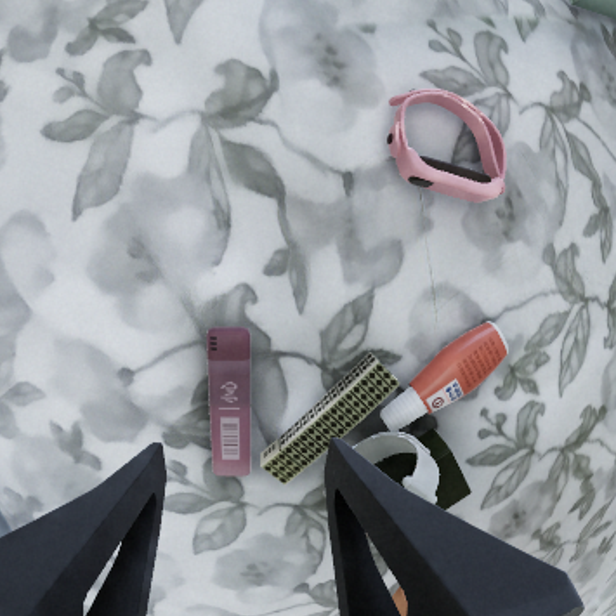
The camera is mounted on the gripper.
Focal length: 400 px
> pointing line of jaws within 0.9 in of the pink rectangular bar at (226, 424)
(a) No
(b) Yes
a
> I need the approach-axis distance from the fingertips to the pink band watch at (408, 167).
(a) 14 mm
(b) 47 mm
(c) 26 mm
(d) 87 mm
d
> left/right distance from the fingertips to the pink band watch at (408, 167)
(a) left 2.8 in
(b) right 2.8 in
b
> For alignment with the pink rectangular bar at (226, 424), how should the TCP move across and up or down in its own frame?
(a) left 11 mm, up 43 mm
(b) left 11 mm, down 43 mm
b
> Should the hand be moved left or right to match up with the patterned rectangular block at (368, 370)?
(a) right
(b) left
a
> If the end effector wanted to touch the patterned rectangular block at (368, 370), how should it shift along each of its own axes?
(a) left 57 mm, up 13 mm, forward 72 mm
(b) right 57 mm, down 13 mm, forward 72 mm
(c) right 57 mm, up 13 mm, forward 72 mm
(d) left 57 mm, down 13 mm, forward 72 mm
b
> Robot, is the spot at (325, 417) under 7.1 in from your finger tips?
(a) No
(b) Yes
b
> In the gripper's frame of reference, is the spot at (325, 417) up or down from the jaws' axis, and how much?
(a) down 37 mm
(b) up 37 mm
a
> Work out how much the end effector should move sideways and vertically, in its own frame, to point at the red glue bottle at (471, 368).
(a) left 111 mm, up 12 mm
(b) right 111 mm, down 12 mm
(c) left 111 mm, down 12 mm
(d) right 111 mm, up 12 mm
b
